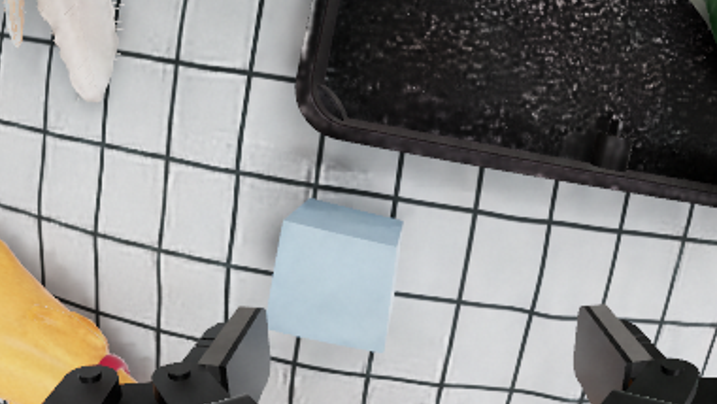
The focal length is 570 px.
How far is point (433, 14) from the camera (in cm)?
25.5
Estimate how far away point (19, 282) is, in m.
0.24
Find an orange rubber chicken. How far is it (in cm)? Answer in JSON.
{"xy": [33, 335], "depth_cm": 22.7}
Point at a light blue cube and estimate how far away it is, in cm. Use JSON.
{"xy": [346, 244], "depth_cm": 21.9}
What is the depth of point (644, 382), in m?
0.10
